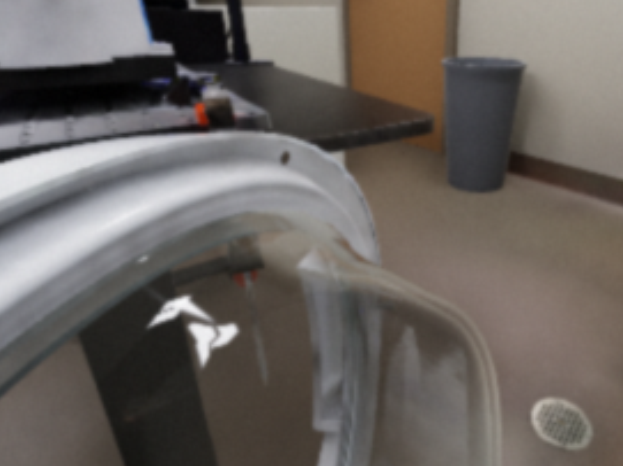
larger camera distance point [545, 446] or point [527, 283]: Point [527, 283]
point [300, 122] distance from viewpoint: 15.9 inches
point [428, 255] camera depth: 61.0 inches
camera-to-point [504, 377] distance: 40.6 inches
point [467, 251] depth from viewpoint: 60.8 inches
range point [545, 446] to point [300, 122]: 34.5 inches
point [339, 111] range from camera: 17.3 inches
